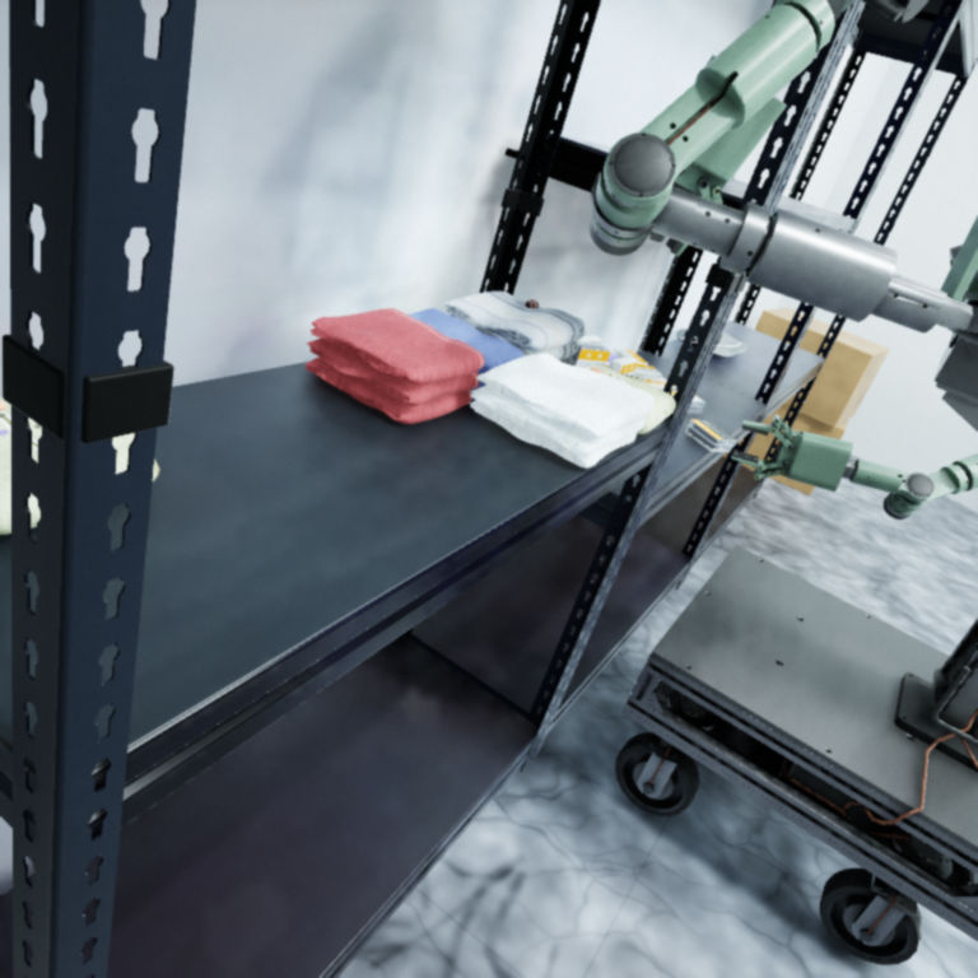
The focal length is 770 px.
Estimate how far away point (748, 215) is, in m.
0.737
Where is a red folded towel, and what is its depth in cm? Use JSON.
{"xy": [439, 373], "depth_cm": 84.6}
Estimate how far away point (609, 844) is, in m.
1.344
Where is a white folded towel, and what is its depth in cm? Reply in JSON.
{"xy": [566, 386], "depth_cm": 93.1}
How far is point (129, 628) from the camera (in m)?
0.356
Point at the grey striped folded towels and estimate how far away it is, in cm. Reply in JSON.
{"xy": [540, 330], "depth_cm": 103.4}
